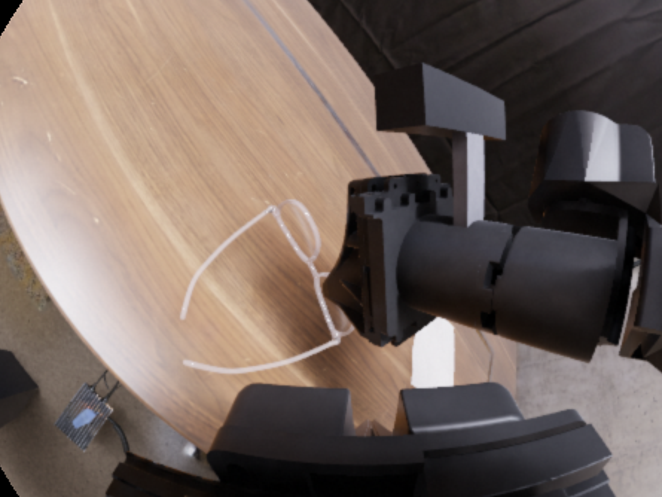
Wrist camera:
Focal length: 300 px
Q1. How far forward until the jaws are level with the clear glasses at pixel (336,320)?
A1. 13.0cm

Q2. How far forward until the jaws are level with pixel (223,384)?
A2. 5.9cm

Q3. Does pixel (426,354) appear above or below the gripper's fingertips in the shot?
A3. Above

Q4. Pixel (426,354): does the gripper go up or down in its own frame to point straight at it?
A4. Down

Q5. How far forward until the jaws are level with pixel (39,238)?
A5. 1.1cm

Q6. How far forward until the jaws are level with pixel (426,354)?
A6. 26.9cm

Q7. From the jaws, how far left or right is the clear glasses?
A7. Left by 2.9cm

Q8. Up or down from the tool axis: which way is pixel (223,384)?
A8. Down

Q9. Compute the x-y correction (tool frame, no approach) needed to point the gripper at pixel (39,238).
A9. Left by 23.3cm; up by 10.5cm

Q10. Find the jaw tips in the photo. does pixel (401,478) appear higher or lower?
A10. Lower

